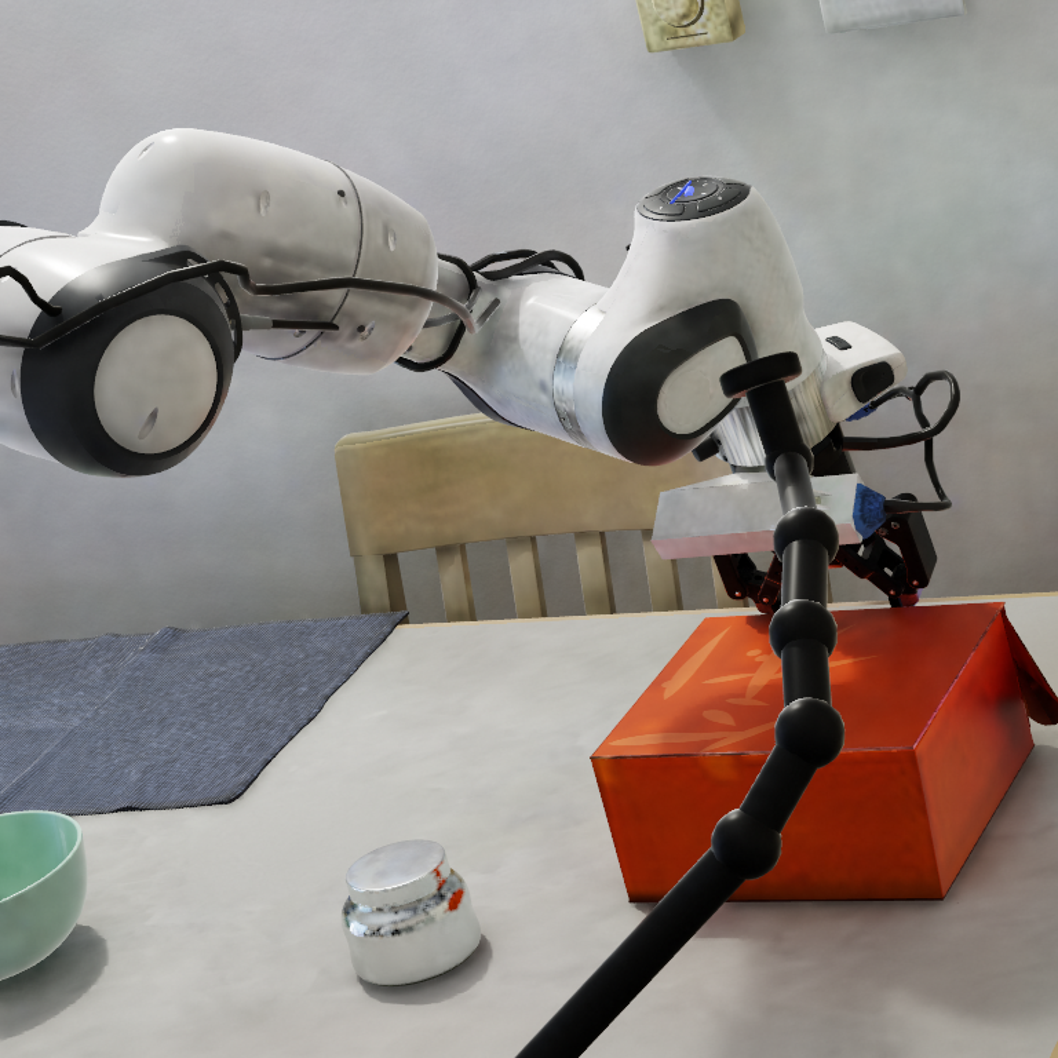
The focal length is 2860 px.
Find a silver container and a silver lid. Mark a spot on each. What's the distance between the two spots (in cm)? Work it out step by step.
Silver container: at (378, 949), depth ≈ 173.6 cm
Silver lid: at (413, 863), depth ≈ 175.3 cm
Difference in the image plane ≈ 5.5 cm
Depth difference = 175.3 − 173.6 = 1.7 cm
Straight-line distance = √(difference in the image plane² + depth difference²) = √(5.5² + 1.7²) = 5.8 cm
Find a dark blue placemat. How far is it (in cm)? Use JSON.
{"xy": [167, 703], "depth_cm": 226.7}
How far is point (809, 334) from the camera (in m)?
1.756
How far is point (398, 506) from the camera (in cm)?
234.5
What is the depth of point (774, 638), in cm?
121.1
